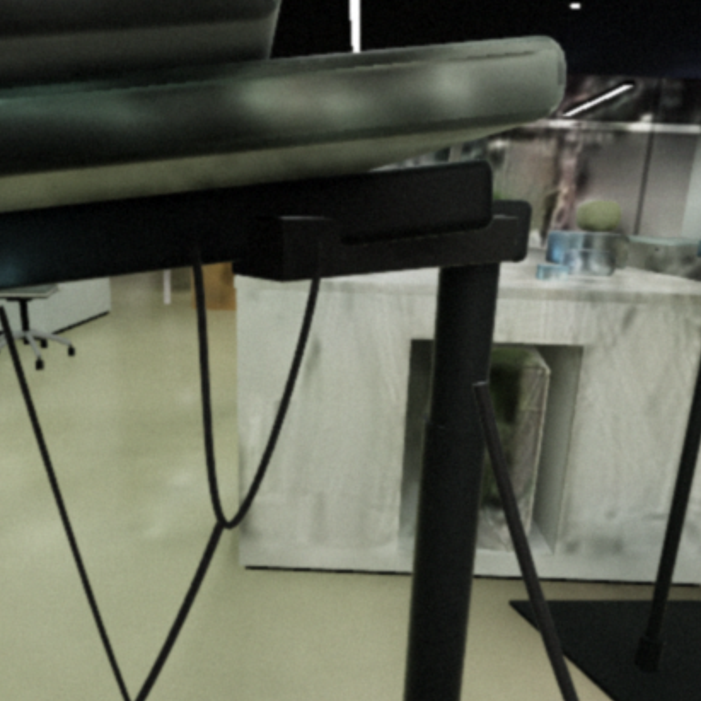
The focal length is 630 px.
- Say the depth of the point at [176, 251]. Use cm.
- Estimated at 18.8 centimetres.
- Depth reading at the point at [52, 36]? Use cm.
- Somewhere near 6.5 centimetres.
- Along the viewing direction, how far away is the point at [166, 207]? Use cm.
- Looks like 18.5 centimetres.
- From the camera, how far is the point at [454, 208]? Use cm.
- Depth: 19.8 centimetres.
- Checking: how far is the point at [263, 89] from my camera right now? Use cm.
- Somewhere near 7.9 centimetres.
